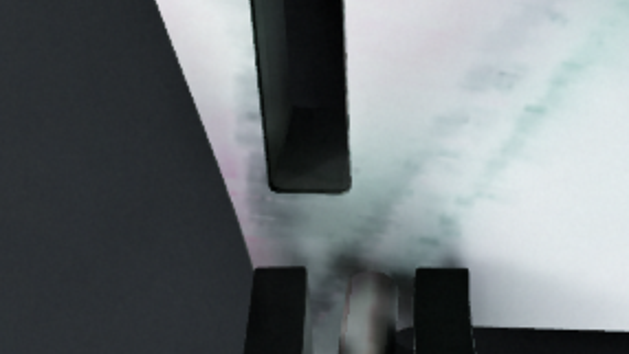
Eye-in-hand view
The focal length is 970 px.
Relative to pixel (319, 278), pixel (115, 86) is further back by 2.7 centimeters.
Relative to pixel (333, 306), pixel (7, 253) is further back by 5.5 centimeters.
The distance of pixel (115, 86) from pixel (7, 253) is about 5.1 centimeters.
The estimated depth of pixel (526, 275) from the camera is 13.6 centimeters.
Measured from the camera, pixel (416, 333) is 12.1 centimeters away.
